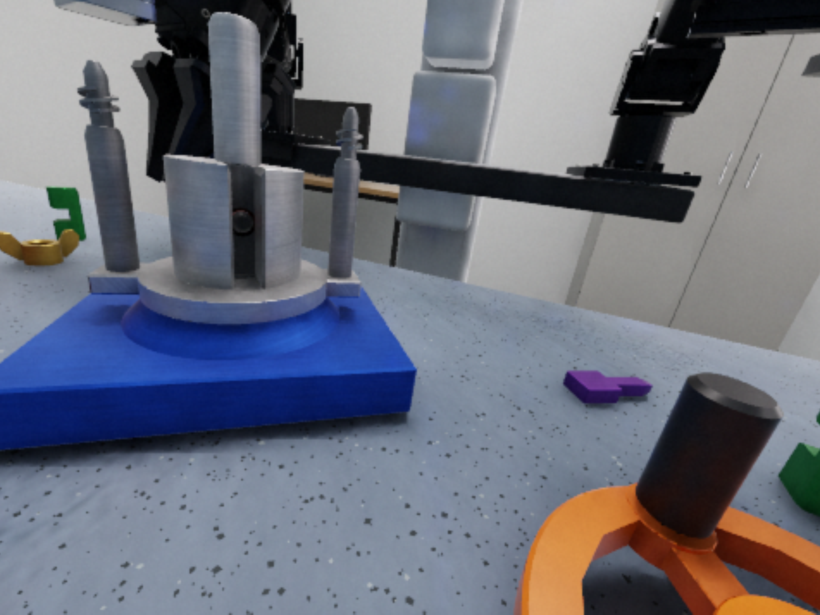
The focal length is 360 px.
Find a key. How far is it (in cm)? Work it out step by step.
Location: (581, 383)
Endpoints: (565, 386), (652, 386)
Size in the image = 652 - 565 = 87 px
Actual size ≈ 4.7 cm
Distance = focal length · actual size / size in the image = 360 · 4.7 / 87 = 19.4 cm
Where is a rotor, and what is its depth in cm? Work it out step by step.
Location: (238, 147)
Endpoints: (233, 14), (233, 289)
Size in the image = 289 - 14 = 275 px
Actual size ≈ 9.9 cm
Distance = focal length · actual size / size in the image = 360 · 9.9 / 275 = 13.0 cm
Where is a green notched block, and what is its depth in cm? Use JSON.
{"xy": [55, 200], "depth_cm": 31.6}
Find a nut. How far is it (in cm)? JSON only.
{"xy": [35, 252], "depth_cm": 26.0}
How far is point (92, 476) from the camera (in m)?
0.110
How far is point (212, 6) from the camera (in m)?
0.246
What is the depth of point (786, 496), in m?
0.138
